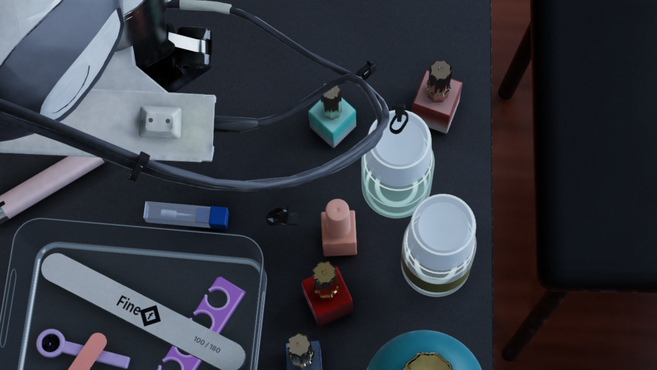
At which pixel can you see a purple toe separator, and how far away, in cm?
(217, 314), 105.3 cm

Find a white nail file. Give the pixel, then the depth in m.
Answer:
[147,319], 1.047 m

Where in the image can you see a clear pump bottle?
[444,263]

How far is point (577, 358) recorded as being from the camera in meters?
1.788

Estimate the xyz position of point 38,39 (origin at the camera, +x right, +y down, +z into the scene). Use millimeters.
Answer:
(-144, -72, 692)

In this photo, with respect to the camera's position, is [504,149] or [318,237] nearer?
[318,237]

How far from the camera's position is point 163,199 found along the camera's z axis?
3.580 feet

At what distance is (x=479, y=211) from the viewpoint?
3.548ft

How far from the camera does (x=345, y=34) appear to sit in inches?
44.39

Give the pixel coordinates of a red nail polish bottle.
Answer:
(331, 311)

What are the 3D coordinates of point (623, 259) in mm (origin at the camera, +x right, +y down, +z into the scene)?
(288, 73, 1364)

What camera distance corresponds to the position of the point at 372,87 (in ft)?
3.654

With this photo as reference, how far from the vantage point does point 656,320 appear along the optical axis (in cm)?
180.0

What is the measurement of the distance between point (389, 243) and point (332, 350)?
0.093m

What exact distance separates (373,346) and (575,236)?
387mm

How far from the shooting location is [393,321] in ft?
3.472

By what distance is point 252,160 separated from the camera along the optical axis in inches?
43.25

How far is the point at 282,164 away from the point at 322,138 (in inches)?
1.50

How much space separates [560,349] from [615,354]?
0.071 meters

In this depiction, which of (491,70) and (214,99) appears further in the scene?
(491,70)

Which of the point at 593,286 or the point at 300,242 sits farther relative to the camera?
the point at 593,286
